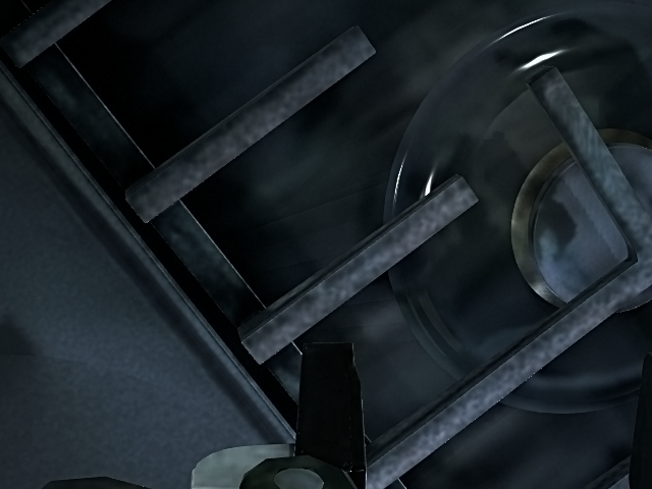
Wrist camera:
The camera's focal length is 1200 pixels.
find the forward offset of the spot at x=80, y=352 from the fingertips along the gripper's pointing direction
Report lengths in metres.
Roughly 0.183 metres ahead of the tips.
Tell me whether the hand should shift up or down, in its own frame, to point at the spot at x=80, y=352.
For pointing at the spot at x=80, y=352, the required vertical shift in the gripper's frame is down.
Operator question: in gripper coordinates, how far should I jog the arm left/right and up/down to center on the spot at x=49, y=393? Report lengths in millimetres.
Move the gripper 100 millimetres left and 81 millimetres down.
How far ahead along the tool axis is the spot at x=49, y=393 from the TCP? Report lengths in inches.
7.1 inches from the fingertips.
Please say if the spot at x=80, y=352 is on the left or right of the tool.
Left, judging by the image.
